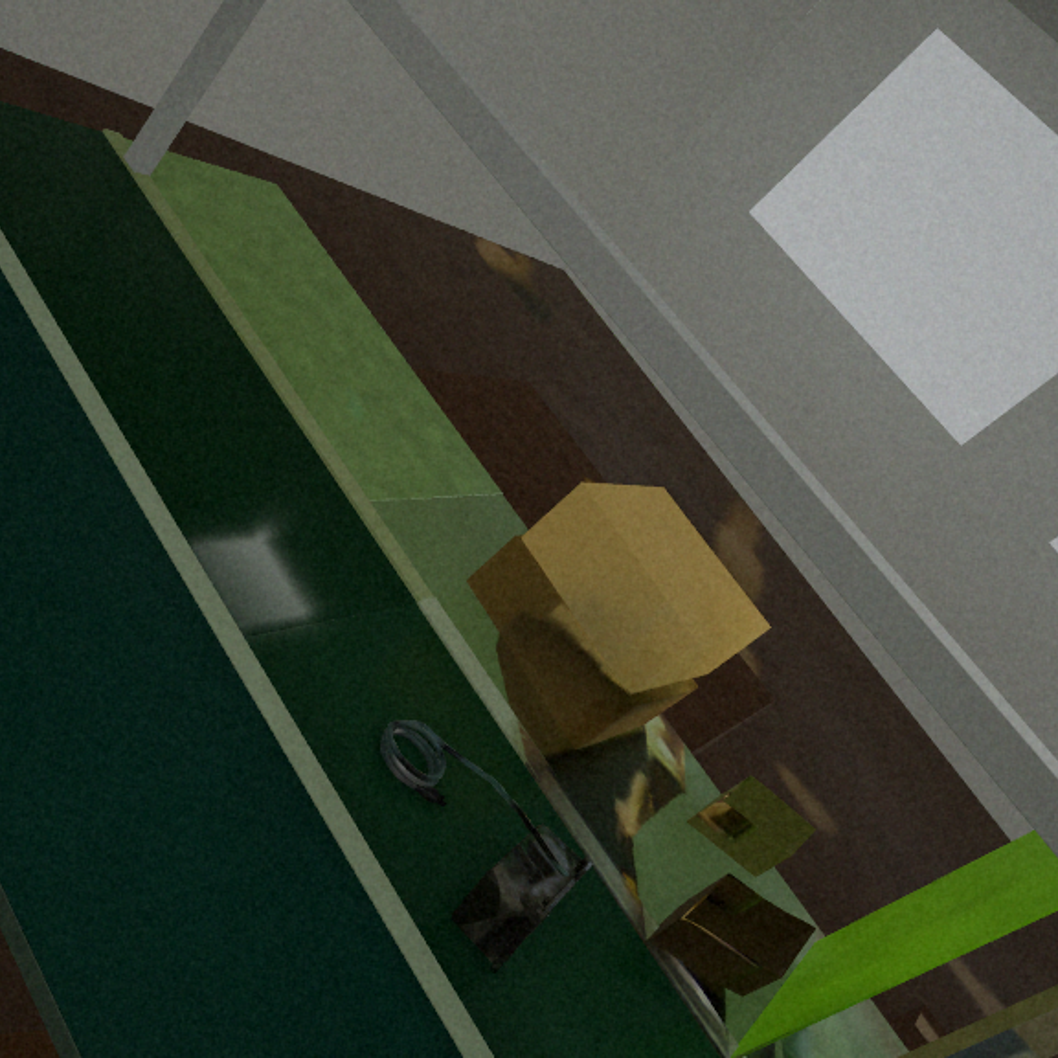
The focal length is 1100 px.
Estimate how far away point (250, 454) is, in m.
1.668
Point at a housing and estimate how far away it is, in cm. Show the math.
Position in the image: (500, 913)
Endpoints: (490, 870), (545, 919)
Size in the image = sqrt((545 - 490)^2 + (919 - 870)^2) = 74 px
True size ≈ 8.0 cm
Depth = focal length * true size / size in the image = 1100 * 8.0 / 74 = 118.9 cm
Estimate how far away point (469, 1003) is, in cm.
122.5
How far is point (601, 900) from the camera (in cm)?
150.8
